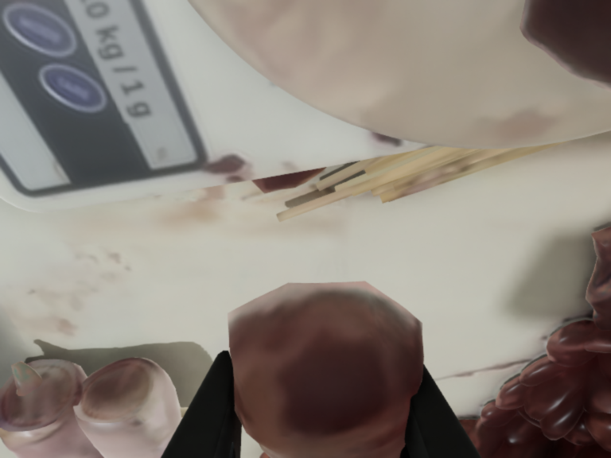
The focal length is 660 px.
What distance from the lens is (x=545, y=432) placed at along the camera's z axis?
268 millimetres

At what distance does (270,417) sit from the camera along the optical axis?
98mm

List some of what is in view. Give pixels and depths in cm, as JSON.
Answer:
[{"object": "skewer", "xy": [508, 157], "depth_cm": 19.1}]

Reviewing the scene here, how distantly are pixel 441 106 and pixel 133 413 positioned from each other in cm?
16.3

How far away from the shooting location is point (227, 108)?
159 mm

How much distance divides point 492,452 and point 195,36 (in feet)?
0.735

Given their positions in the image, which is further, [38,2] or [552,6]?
[38,2]

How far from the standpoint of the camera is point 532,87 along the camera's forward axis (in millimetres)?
136

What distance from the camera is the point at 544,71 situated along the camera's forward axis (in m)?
0.134

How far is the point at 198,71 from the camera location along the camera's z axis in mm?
153

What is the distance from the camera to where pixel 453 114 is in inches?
5.55

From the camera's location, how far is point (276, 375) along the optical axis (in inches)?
3.79

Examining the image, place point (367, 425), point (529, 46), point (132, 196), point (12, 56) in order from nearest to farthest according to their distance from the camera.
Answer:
point (367, 425)
point (529, 46)
point (12, 56)
point (132, 196)

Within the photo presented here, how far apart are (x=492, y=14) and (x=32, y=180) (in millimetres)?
126

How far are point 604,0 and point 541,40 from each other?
13 mm

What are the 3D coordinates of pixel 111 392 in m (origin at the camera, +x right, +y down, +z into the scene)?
(-0.072, 0.061, 0.245)

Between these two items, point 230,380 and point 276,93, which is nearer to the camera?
point 230,380

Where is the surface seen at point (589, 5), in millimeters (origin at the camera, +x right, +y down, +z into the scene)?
(47, -37, 108)
